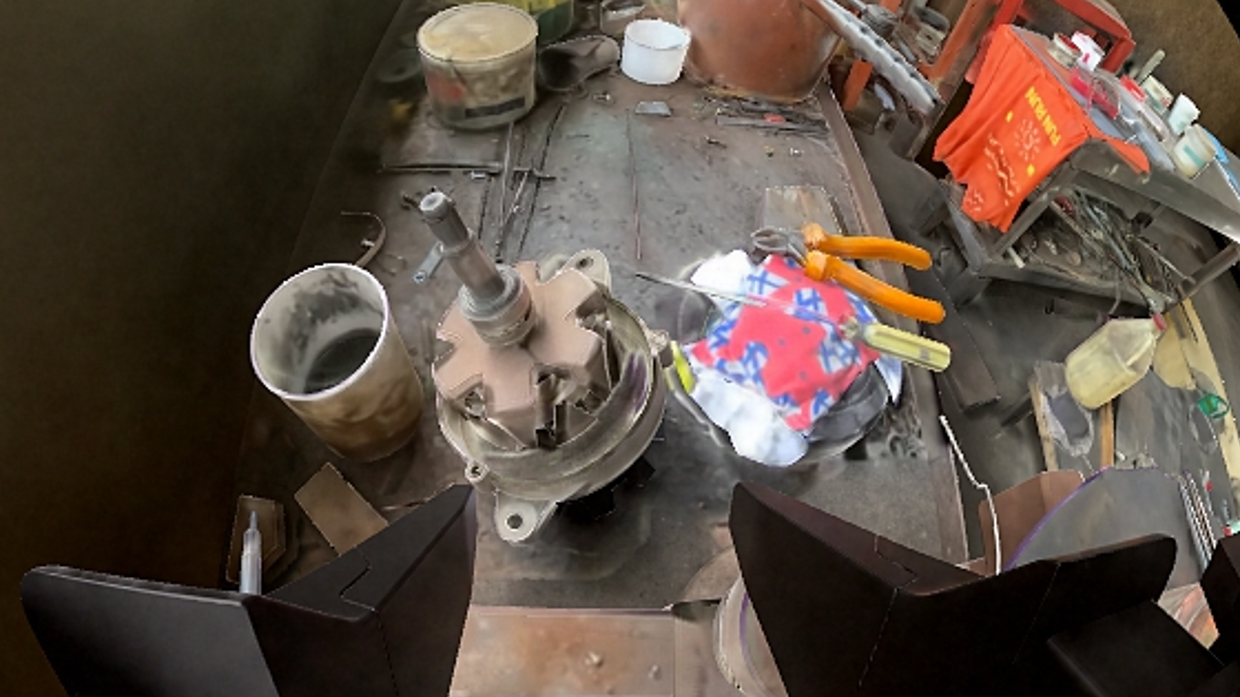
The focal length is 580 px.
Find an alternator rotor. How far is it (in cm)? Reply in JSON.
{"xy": [541, 366], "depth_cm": 28.2}
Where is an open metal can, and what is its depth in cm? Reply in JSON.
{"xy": [364, 414], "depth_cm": 31.7}
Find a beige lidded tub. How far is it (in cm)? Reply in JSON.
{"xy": [479, 96], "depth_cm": 46.0}
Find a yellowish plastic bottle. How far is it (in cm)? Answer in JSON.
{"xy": [1128, 359], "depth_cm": 88.2}
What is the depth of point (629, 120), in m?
0.51
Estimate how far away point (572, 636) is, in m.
0.23
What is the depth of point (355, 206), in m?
0.46
